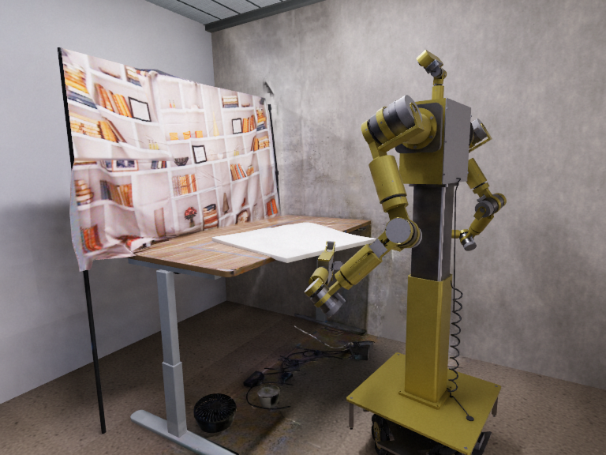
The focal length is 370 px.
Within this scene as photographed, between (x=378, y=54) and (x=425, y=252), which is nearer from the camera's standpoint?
(x=425, y=252)

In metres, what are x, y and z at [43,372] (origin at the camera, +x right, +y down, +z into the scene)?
(-1.544, 0.863, 2.199)

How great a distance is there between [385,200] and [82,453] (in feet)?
5.734

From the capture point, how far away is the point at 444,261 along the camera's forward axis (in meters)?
1.449

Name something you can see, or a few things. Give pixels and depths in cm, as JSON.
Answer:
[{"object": "long off-white slab", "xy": [296, 238], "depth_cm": 194.9}, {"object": "tub", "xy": [272, 392], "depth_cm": 196.7}, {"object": "fan", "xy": [223, 408], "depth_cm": 182.6}]

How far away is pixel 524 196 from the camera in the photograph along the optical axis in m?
2.131

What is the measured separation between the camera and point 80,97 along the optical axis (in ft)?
5.050

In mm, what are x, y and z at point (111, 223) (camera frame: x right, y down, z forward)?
(-880, -16, 1698)

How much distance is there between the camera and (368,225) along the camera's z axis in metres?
2.663

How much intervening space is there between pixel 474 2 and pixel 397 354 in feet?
6.615

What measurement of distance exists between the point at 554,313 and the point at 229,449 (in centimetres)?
191.4

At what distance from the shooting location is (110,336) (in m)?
2.551

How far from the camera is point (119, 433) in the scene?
1.782 m

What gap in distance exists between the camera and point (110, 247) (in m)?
1.669

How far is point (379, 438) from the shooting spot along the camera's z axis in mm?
1577

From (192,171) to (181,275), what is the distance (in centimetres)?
122.4

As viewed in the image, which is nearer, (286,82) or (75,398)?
(75,398)

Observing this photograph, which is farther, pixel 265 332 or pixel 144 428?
pixel 265 332
